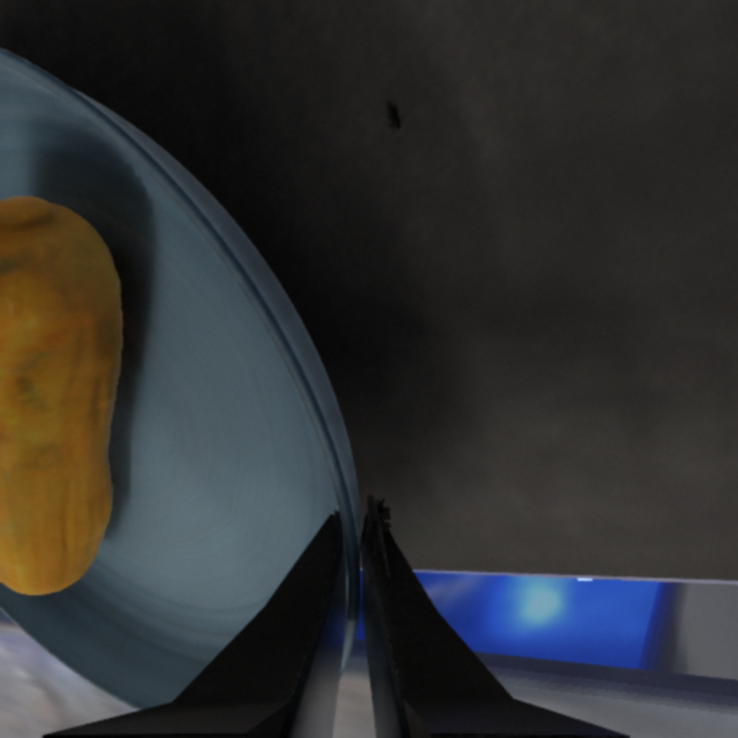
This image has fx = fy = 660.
Estimate the distance between the camera and point column 326, row 378. I need it in millimeters. Answer: 132 mm
I want to know how far point column 265, row 649 is from the camera. I need it in millimeters. Answer: 99 mm
Give me the range from the camera to point column 436, row 19. I need it in millimeters. Answer: 139 mm
Which one is more distant from the lens: point column 479, row 143 or point column 699, row 600? Answer: Point column 699, row 600
What's the camera depth reading for point column 300, row 176, in millimeters? Answer: 171 mm
Tell me how far into the scene point column 499, row 205 sits, measured from the camera. I need it in millimeters. Answer: 148 mm
